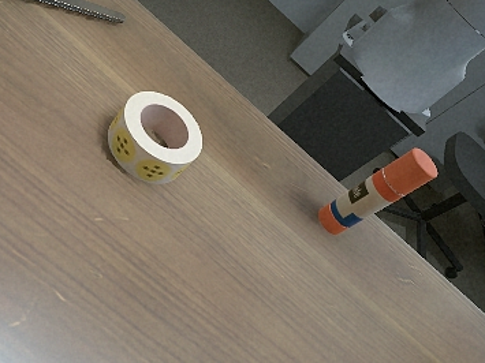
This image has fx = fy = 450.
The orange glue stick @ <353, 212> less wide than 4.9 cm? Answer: yep
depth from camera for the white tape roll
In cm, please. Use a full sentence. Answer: The camera sees the white tape roll at a depth of 33.4 cm.
